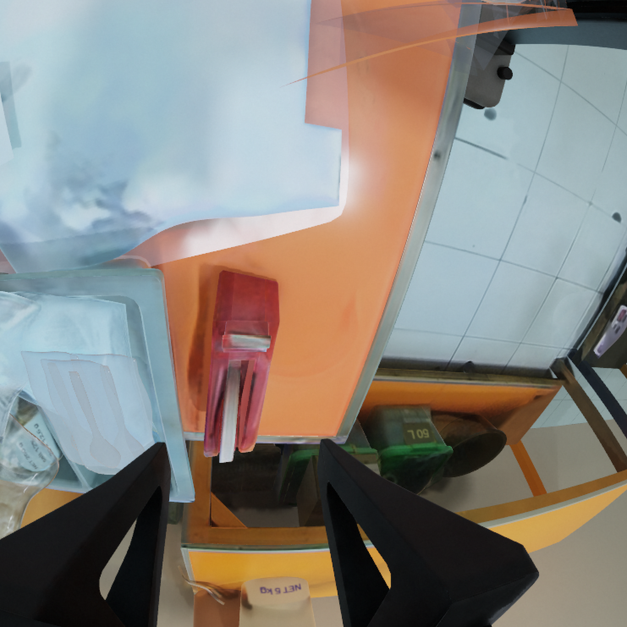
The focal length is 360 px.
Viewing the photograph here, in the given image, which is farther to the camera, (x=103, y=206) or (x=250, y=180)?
(x=250, y=180)

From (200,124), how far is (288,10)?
0.102m

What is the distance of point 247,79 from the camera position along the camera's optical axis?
20.1cm

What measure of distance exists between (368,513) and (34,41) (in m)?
0.300

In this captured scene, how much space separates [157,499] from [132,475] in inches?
0.89

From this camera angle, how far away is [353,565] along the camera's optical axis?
3.24 inches

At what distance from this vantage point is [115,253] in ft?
0.762

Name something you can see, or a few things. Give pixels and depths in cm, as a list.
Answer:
- red tape dispenser (235, 334): 24.5 cm
- clear wrapped spoon (68, 393): 17.4 cm

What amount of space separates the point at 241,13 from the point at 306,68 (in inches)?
2.34

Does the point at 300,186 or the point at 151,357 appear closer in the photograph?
the point at 151,357

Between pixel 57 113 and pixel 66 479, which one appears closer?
pixel 57 113

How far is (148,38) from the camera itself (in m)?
0.163

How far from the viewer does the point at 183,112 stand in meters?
0.197

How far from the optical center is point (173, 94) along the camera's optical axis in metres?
0.189

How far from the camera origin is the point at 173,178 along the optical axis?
0.720ft

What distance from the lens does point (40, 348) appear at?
178 mm

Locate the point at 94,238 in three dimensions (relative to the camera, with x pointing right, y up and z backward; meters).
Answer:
(-0.153, 0.058, -0.219)

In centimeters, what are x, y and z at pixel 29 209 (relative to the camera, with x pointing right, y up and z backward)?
(-19.4, 8.1, -18.9)
